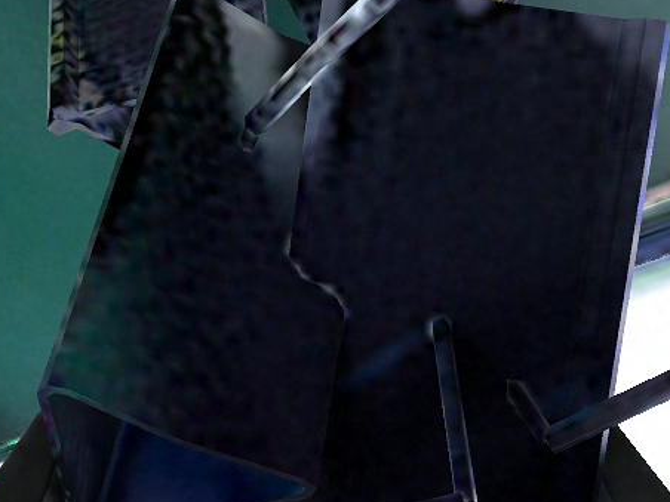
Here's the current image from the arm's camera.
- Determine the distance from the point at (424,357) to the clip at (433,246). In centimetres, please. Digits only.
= 1.0
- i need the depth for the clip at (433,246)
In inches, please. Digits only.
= 4.5
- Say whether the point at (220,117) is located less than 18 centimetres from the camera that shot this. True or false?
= true
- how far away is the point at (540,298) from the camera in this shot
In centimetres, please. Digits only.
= 11.5
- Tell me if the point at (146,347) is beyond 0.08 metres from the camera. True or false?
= true
